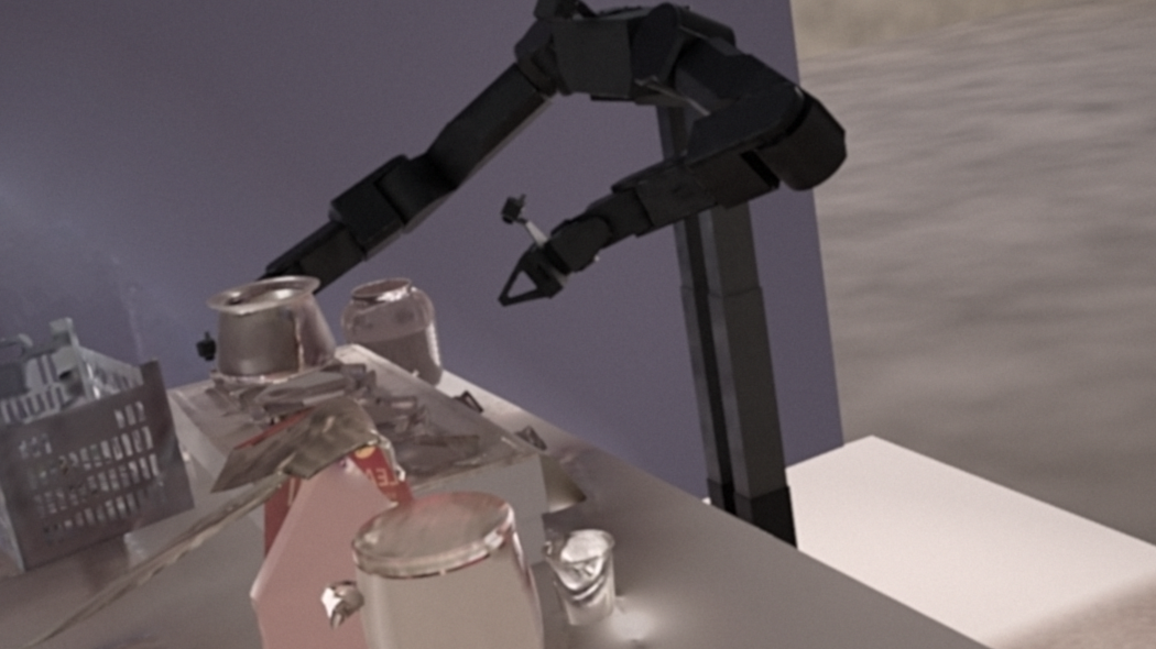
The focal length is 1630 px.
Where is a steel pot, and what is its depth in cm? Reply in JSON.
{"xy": [259, 337], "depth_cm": 231.0}
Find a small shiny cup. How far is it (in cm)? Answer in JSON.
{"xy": [591, 600], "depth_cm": 179.1}
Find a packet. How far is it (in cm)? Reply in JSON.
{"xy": [311, 535], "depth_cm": 176.2}
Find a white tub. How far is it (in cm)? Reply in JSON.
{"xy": [428, 625], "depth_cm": 158.1}
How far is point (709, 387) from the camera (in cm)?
272.8
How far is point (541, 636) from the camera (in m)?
1.665
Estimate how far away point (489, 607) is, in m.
1.591
